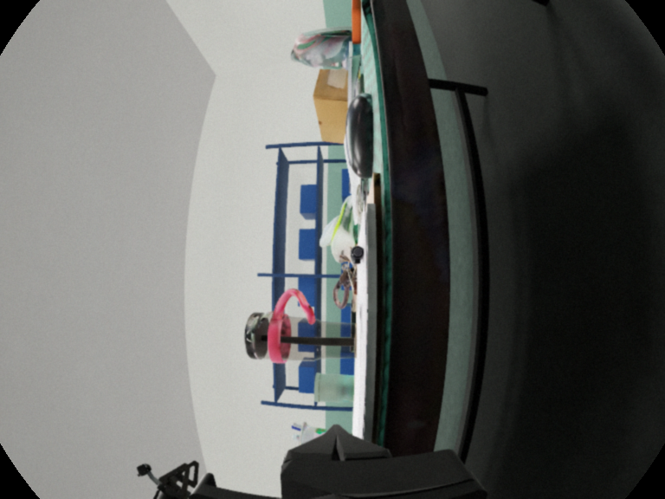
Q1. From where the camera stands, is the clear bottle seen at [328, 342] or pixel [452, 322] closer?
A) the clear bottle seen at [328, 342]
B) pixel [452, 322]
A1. A)

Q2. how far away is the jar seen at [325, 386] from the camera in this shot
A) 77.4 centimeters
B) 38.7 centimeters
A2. A)

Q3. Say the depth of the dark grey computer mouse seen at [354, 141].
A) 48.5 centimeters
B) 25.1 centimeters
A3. B)

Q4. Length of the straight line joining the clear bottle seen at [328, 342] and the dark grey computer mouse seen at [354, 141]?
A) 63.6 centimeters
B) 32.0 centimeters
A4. B)

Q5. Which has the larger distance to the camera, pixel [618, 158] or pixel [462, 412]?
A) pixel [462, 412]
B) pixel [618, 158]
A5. A)

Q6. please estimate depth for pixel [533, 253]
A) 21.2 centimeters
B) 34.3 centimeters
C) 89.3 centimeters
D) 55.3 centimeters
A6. C)

